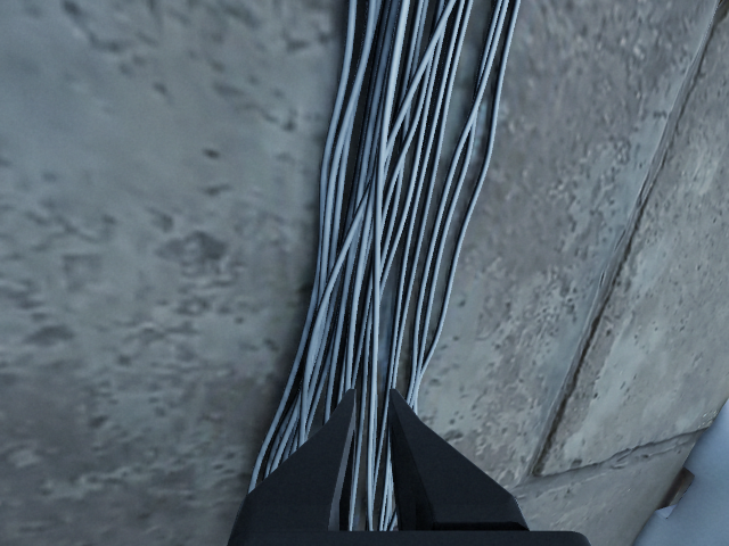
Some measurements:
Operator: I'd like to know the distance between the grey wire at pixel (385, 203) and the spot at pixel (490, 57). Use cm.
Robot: Roughly 8 cm in a straight line.
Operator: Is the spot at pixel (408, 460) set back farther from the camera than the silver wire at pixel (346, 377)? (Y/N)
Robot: N
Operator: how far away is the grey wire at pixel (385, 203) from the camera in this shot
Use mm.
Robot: Roughly 165 mm from the viewpoint.
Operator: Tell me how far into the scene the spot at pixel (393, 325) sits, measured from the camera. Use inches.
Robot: Around 8 in.
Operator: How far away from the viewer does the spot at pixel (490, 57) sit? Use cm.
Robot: Somewhere near 17 cm.
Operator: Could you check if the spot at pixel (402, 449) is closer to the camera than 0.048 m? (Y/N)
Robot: N
